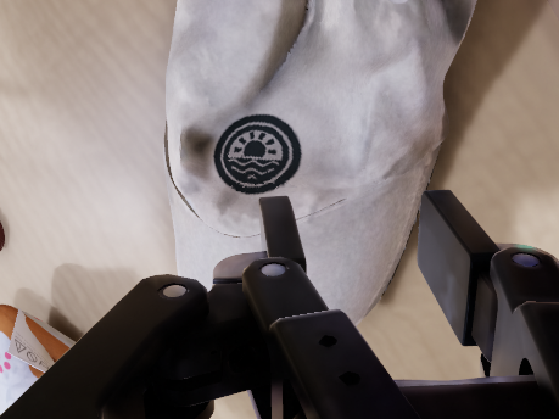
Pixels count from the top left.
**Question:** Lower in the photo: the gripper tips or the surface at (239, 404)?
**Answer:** the surface at (239, 404)

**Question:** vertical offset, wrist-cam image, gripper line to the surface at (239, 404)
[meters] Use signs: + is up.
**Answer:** -0.192

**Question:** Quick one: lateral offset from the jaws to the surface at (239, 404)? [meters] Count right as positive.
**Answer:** -0.024

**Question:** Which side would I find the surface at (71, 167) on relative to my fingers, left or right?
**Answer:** left

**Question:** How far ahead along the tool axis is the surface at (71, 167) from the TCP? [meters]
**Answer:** 0.207

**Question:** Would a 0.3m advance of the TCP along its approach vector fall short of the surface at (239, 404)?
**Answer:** no

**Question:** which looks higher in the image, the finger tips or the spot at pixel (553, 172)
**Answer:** the spot at pixel (553, 172)

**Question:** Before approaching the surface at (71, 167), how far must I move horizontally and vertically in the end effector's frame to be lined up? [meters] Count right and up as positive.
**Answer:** -0.120, -0.055

